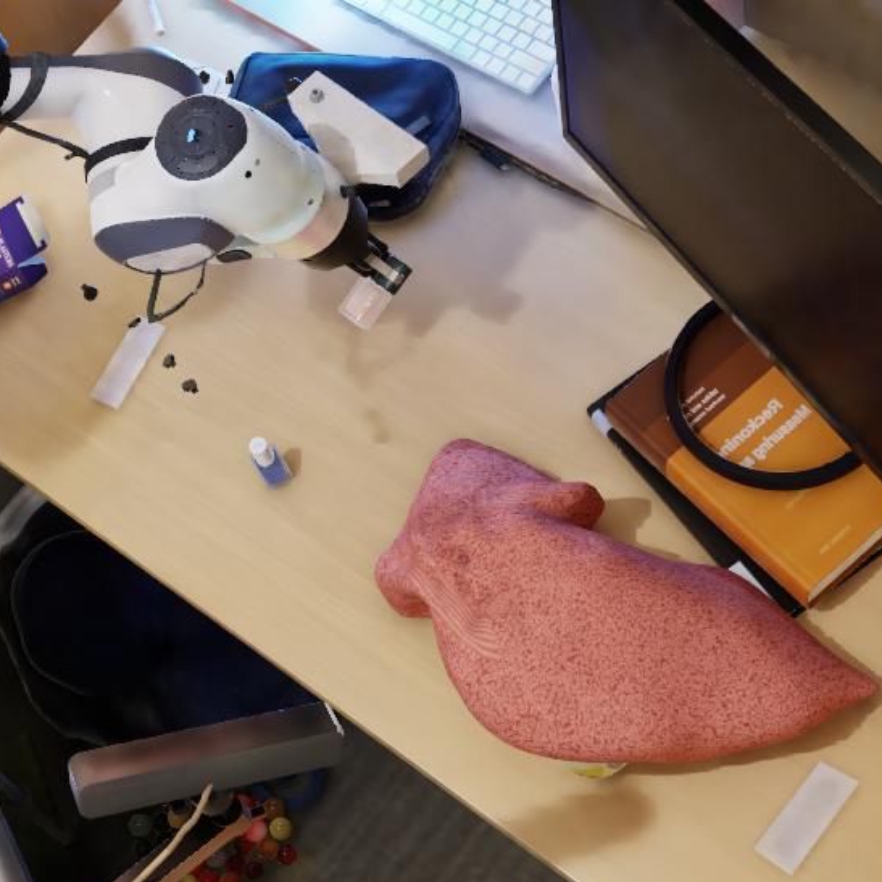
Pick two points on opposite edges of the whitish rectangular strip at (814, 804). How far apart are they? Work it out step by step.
True size ≈ 9.4 cm
Edge pixels: (772, 862), (839, 770)
Size in pixels = √((839 - 772)² + (862 - 770)²) = 114 px
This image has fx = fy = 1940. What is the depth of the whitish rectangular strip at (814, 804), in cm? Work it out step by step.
Distance = focal length · true size / size in pixels = 1940 · 9.4 / 114 = 160.0 cm
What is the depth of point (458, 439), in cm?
178.1
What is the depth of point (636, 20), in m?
1.464
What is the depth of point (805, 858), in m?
1.571
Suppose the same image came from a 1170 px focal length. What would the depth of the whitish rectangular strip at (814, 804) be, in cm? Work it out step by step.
Distance = focal length · true size / size in pixels = 1170 · 9.4 / 114 = 96.5 cm
